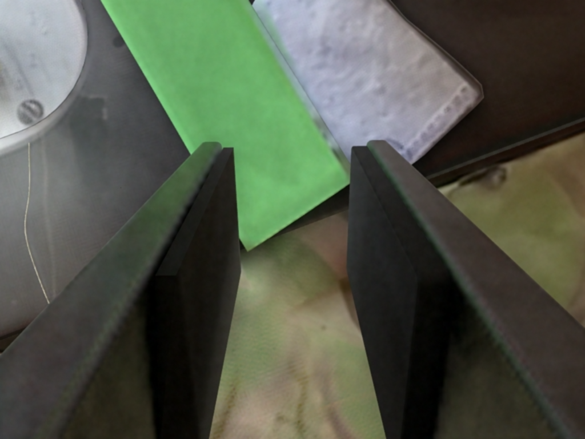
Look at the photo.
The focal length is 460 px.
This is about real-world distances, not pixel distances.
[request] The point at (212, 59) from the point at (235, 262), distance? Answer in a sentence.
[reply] The Euclidean distance from the point at (212, 59) to the point at (235, 262) measures 2.9 inches.
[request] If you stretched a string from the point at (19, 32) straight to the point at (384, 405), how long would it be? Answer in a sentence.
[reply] distance from the point at (19, 32) to the point at (384, 405) is roughly 5.8 inches
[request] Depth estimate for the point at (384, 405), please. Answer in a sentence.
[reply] Relative to the camera, the point at (384, 405) sits at a depth of 2.4 inches.
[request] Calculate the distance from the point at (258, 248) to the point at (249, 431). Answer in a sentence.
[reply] A straight line from the point at (258, 248) to the point at (249, 431) would be 2.1 inches long.
